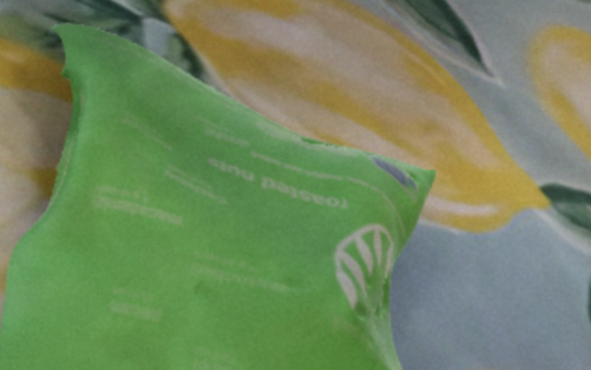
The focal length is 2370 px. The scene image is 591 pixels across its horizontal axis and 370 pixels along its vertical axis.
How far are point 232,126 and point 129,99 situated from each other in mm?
25

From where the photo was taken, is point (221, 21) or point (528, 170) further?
point (528, 170)

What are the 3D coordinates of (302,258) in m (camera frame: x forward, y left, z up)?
(0.405, -0.001, -0.013)

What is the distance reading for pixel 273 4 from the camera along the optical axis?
0.508 metres

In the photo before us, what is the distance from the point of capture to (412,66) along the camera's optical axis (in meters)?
0.524

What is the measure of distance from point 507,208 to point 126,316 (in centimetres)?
14.1

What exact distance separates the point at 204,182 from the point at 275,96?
7.6 centimetres

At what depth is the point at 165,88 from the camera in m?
0.423

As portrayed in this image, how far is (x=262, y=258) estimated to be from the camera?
402 mm

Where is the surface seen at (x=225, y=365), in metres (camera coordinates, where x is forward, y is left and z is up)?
(0.391, 0.012, -0.030)

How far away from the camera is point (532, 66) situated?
559 millimetres

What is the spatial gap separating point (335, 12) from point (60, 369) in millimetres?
170

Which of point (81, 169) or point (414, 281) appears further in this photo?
point (414, 281)

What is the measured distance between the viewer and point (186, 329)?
391 mm

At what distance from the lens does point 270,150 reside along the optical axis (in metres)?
0.427

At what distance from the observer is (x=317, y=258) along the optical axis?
407mm

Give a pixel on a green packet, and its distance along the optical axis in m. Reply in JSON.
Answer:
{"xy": [216, 240], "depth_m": 0.400}
